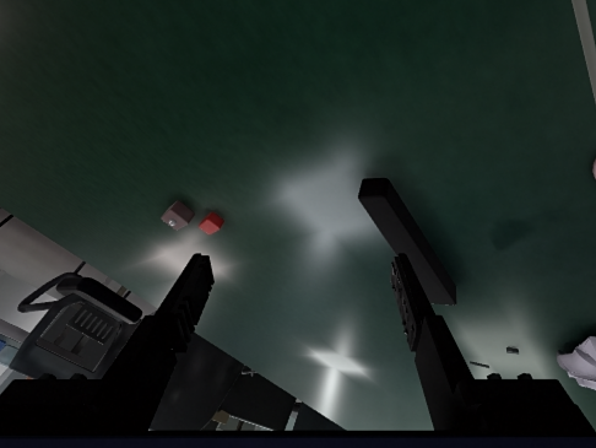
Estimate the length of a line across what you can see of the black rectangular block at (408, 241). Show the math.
True size: about 2.5 cm
Edge pixels: (393, 252), (423, 233)
Size in the image = sqrt((423 - 393)^2 + (252 - 233)^2) = 36 px
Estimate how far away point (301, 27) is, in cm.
15.0
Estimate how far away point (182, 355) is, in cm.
142.1
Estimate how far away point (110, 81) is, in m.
0.206
